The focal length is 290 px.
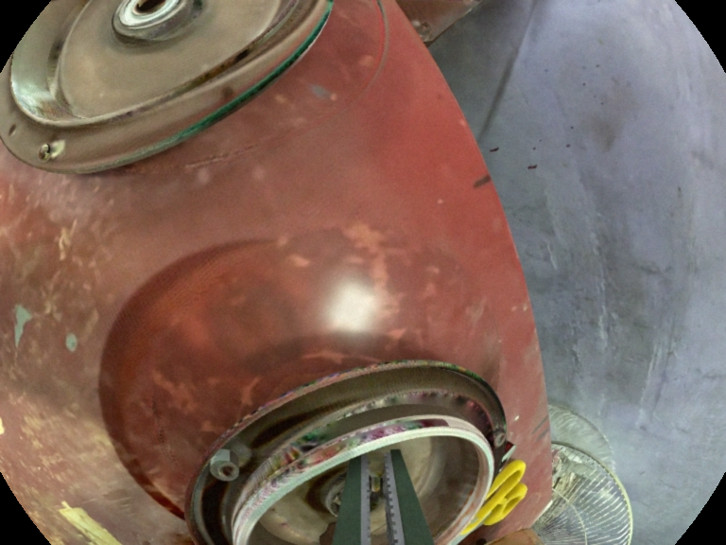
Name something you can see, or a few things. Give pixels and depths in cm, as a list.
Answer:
- white wire fan guard (593, 456): 35.1 cm

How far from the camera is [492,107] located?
468mm

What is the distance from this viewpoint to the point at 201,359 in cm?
10.8

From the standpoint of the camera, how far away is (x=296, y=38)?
8.3 centimetres

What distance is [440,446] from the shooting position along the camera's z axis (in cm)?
15.8

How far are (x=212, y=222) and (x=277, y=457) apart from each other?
3.91 inches

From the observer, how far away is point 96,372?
3.39 inches

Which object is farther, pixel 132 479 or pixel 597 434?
pixel 597 434

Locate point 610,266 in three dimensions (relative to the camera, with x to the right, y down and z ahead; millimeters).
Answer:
(480, -12, 408)

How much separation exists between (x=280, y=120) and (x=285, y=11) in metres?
0.051

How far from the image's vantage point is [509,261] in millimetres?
175

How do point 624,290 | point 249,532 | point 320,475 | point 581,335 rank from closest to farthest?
point 249,532 → point 320,475 → point 624,290 → point 581,335

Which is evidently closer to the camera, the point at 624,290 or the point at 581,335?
the point at 624,290

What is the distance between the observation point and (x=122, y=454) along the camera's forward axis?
89 millimetres

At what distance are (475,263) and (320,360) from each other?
0.341 ft

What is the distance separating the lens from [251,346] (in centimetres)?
11.6

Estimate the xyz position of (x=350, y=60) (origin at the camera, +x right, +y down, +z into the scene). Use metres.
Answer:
(-0.007, -0.114, 0.123)

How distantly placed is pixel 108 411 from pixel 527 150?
0.656 m
